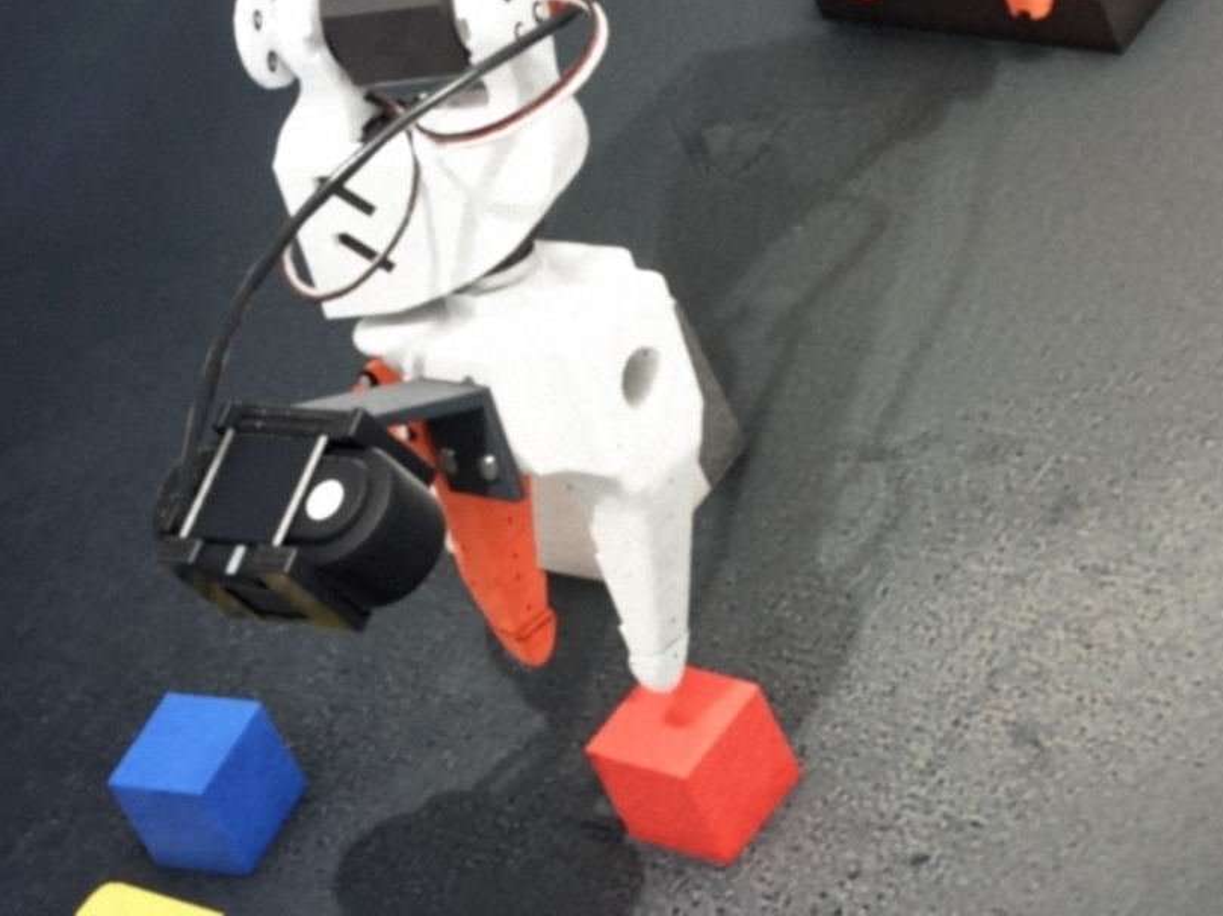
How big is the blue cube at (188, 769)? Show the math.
Real size ≈ 4.0 cm
Endpoints: (139, 737), (277, 829)
Size in pixels = √((277 − 139)² + (829 − 737)²) = 166 px
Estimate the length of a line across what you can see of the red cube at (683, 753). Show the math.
Real size ≈ 4.1 cm
Endpoints: (623, 705), (766, 818)
Size in pixels = √((766 − 623)² + (818 − 705)²) = 182 px
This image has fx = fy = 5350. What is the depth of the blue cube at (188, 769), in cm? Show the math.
Depth = focal length × real size ÷ size in pixels = 5350 × 4.0 ÷ 166 = 128.9 cm
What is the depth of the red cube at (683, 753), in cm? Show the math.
Depth = focal length × real size ÷ size in pixels = 5350 × 4.1 ÷ 182 = 120.5 cm
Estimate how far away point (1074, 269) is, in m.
1.325
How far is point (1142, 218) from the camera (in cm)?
133.1
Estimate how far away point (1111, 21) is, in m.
1.380
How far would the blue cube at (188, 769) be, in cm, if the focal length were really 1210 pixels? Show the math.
Depth = focal length × real size ÷ size in pixels = 1210 × 4.0 ÷ 166 = 29.2 cm
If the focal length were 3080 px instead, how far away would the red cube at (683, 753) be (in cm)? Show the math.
Depth = focal length × real size ÷ size in pixels = 3080 × 4.1 ÷ 182 = 69.4 cm
